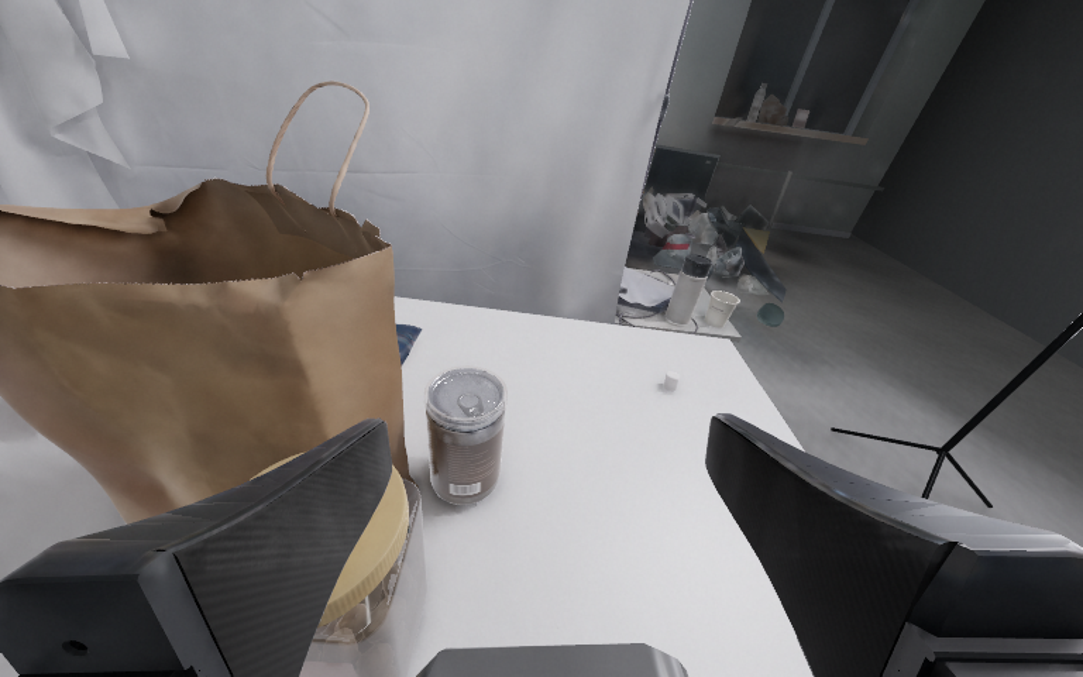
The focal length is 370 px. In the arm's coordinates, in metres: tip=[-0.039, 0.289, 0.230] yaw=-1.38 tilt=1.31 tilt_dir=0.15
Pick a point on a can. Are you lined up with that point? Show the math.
Can: at (467, 399)
Spot straight below the gripper: below the image
Offset right in the image ≈ -0.050 m
Offset up in the image ≈ 0.155 m
Image right, in the arm's axes = (cos(yaw), sin(yaw)) = (cos(-1.38), sin(-1.38)) = (0.190, -0.982)
Image up, in the arm's axes = (-sin(yaw), cos(yaw)) = (0.982, 0.190)
Move = offset right × image right + offset up × image up = -0.050 × (0.190, -0.982) + 0.155 × (0.982, 0.190) = (0.143, 0.079) m
New position = tip + move = (-0.039, 0.289) + (0.143, 0.079) = (0.104, 0.368) m
Length of the move = √(0.143² + 0.079²) = 0.163 m
Lined up (within 0.02 m)? 0.163 ≥ 0.02, so no
